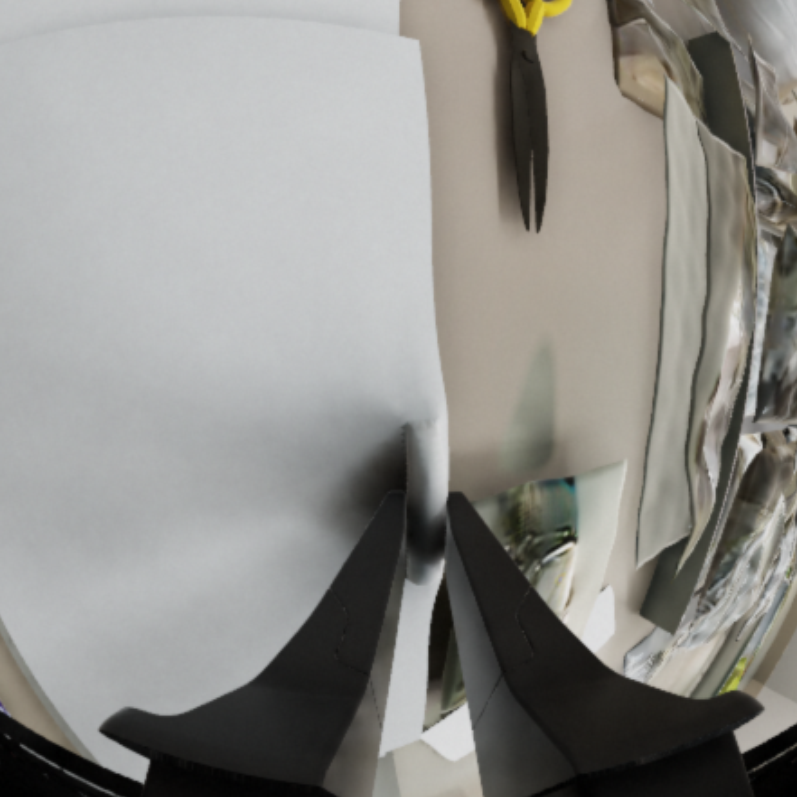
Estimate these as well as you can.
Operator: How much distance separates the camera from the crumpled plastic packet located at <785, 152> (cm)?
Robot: 16.0 centimeters.
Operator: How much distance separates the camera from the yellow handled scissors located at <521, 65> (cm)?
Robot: 12.1 centimeters.
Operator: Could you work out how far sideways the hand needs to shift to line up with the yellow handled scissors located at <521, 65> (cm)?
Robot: Right: 3.9 centimeters.
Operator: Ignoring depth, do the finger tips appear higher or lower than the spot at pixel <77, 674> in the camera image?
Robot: Higher.
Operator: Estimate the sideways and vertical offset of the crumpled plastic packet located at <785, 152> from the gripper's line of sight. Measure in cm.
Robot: Right: 23.3 centimeters, then up: 12.5 centimeters.
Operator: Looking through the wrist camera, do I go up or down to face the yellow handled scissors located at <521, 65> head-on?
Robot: Up.
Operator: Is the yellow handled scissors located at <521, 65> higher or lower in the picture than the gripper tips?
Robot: Higher.
